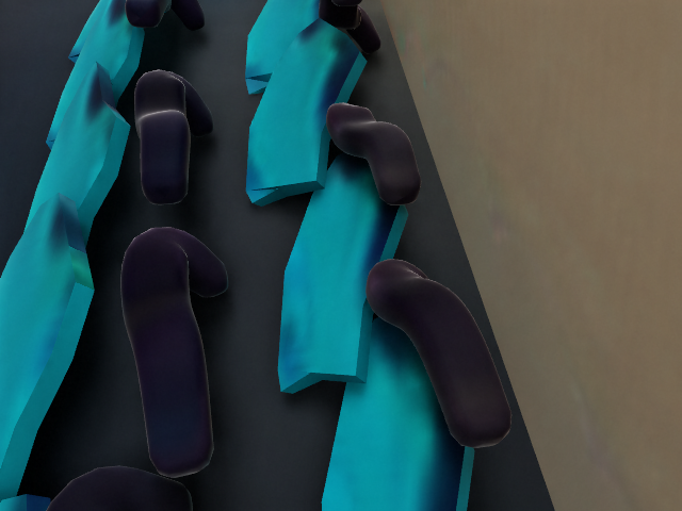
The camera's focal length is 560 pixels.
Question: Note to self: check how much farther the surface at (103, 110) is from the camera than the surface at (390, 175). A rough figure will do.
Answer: Approx. 0.03 metres.

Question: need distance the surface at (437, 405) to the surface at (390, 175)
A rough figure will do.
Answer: Approx. 0.06 metres.

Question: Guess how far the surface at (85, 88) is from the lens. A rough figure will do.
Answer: Approx. 0.18 metres.

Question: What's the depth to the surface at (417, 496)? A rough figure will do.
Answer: Approx. 0.11 metres.

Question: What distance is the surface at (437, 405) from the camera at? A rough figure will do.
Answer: Approx. 0.12 metres.

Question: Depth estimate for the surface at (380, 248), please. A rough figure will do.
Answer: Approx. 0.15 metres.

